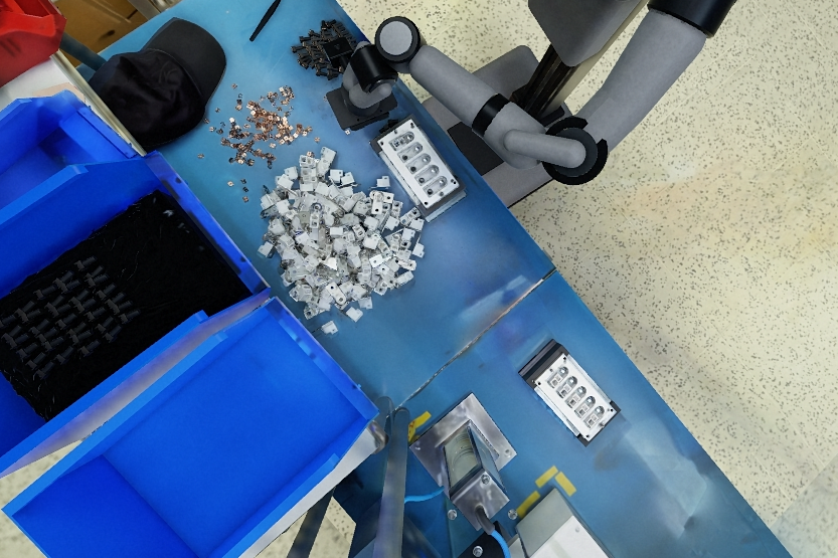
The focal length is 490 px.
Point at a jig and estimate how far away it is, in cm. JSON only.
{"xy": [532, 368], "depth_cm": 99.0}
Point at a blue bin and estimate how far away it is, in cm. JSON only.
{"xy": [229, 414], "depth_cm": 68.6}
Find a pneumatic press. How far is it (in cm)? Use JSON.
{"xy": [471, 451], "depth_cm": 82.0}
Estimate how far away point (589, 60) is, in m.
1.229
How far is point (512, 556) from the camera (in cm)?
76.5
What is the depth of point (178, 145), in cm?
94.1
